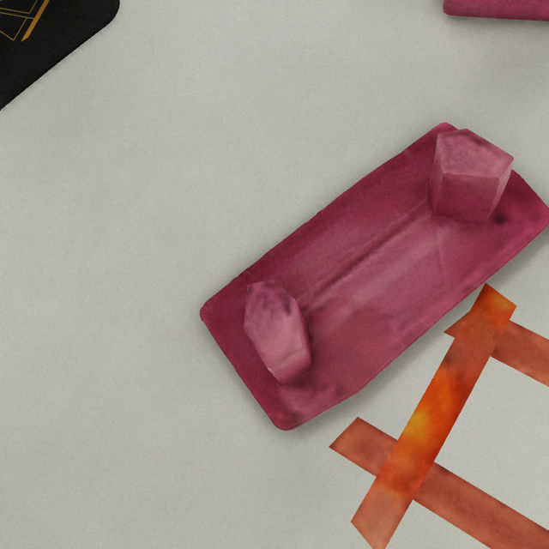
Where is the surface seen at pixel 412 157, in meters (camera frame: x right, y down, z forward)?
(0.063, -0.053, 0.282)

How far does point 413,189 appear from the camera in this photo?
276 millimetres

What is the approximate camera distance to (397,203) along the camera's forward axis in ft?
0.901

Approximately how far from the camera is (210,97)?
1.045 ft

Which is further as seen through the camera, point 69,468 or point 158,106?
point 158,106

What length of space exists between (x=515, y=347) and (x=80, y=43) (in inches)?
10.90

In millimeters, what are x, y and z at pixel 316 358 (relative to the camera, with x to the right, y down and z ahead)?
(17, 35, 255)

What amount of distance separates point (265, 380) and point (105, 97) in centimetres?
18.0

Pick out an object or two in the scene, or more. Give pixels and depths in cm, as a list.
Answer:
- pink bracket [387,287]: 26.1 cm

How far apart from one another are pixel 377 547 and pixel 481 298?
4.22 inches

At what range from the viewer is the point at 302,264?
27.2cm

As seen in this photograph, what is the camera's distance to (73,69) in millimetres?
341

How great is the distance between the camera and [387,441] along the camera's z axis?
24.5 cm

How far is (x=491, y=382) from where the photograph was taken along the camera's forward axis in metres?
0.246

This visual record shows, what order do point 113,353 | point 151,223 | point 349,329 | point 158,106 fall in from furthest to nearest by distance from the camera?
1. point 158,106
2. point 151,223
3. point 113,353
4. point 349,329

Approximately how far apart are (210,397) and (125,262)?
0.079 metres

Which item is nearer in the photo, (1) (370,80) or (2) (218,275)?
(2) (218,275)

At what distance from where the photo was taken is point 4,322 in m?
0.293
